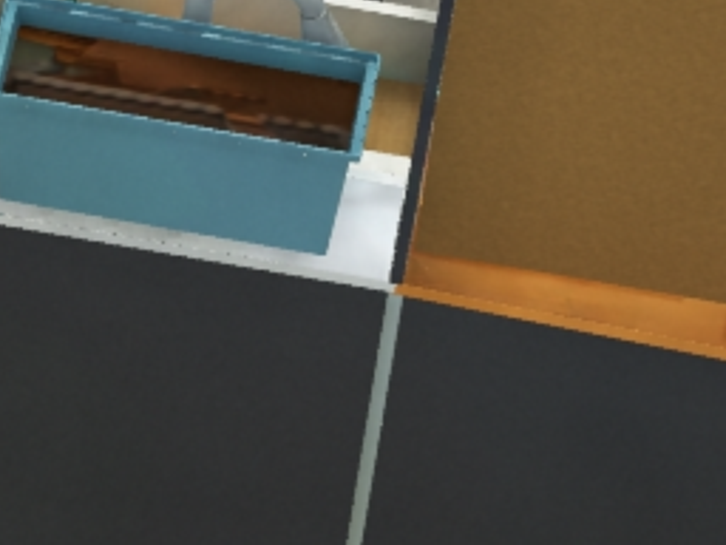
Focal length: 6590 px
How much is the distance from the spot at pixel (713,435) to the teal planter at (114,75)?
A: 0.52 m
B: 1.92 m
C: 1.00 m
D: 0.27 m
A
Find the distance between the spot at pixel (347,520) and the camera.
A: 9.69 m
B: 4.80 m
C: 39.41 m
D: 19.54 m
B
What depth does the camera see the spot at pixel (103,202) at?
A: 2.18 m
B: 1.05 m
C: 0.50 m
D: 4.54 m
D
